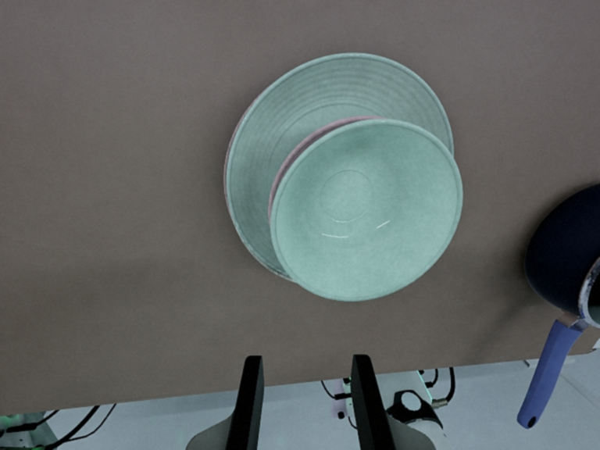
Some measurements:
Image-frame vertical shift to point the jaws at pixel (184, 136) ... up
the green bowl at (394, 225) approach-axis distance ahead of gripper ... 5.5 inches
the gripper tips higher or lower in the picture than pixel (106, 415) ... higher
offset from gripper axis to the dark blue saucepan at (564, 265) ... right: 12.0 inches and down: 2.9 inches
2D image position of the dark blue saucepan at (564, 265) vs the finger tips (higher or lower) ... higher
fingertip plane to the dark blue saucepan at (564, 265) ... 7.6 inches
